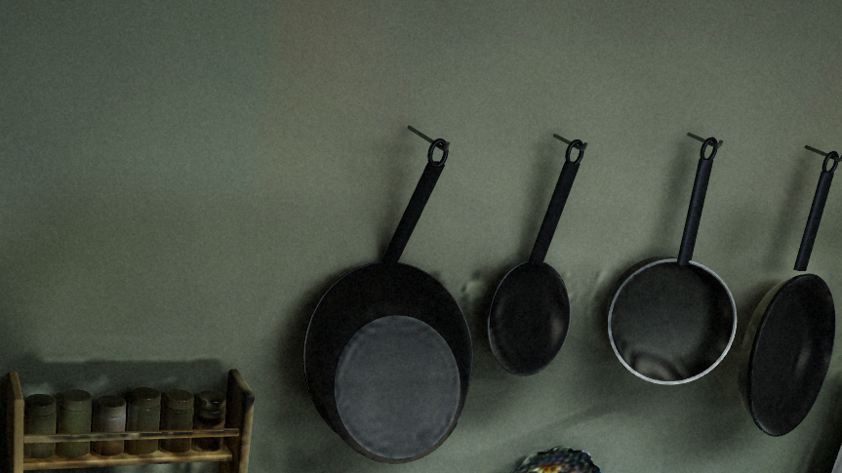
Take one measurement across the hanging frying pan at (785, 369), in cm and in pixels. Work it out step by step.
Physical span ≈ 27.4 cm
Edges: (766, 433), (806, 274)
Span in the image = √((806 - 766)² + (433 - 274)²) = 164 px
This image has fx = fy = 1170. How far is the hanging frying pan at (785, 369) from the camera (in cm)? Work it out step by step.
Distance from the camera = focal length × physical span / span in the image = 1170 × 27.4 / 164 = 195.5 cm
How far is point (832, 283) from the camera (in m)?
2.08
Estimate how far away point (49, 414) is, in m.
1.54
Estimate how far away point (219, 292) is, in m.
1.62
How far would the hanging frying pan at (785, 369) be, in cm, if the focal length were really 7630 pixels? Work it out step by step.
Distance from the camera = focal length × physical span / span in the image = 7630 × 27.4 / 164 = 1274.8 cm
